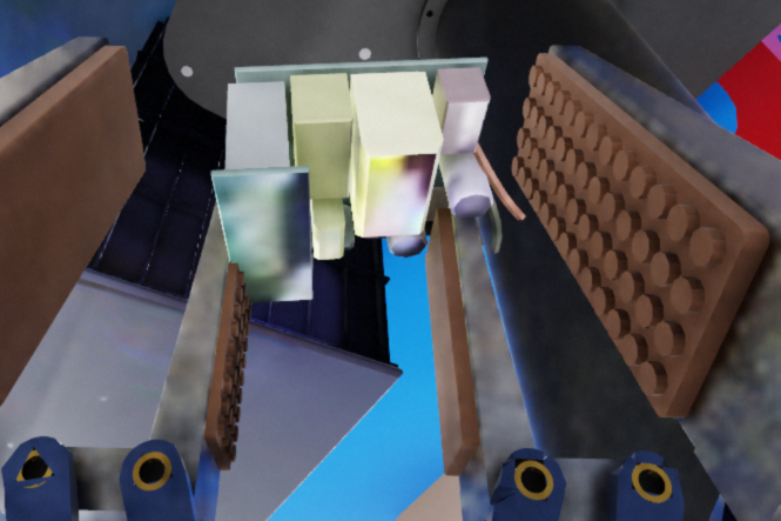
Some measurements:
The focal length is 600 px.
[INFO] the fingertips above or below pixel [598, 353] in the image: Above
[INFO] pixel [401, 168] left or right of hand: Right
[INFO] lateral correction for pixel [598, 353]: Right by 0.113 m
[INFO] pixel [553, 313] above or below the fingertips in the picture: Below
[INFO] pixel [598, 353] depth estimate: 0.253 m
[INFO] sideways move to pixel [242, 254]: Left by 0.018 m
